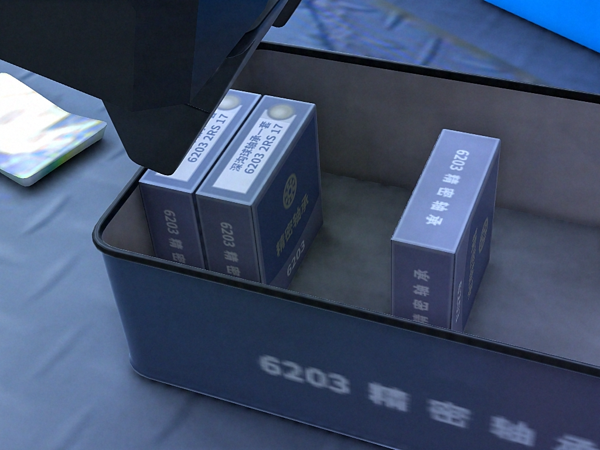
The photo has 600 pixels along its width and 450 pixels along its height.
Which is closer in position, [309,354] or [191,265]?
[309,354]

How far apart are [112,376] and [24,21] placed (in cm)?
15.8

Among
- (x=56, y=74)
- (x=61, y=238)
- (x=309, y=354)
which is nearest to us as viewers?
(x=56, y=74)

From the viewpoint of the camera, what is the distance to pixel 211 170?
25.1 centimetres

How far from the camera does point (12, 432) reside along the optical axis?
0.832ft

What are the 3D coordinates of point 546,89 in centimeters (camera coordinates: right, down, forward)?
(6.8, -3.7, 26.7)

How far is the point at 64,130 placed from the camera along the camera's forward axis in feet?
1.126

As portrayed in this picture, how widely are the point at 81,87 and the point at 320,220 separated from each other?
0.569 ft

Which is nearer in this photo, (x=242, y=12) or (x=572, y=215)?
(x=242, y=12)

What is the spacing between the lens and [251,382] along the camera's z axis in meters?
0.247

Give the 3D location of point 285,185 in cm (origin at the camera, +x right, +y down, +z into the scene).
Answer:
(-0.4, -1.1, 26.0)

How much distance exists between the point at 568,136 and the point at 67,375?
0.155 m

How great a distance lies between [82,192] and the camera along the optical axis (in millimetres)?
324

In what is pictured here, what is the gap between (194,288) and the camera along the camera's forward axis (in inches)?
9.02

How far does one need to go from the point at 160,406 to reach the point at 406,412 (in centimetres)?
6.8

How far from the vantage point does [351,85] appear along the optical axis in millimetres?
292

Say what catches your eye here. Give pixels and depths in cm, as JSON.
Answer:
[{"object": "small box", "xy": [276, 210], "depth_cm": 25.7}]

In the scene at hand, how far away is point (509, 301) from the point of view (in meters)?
0.273
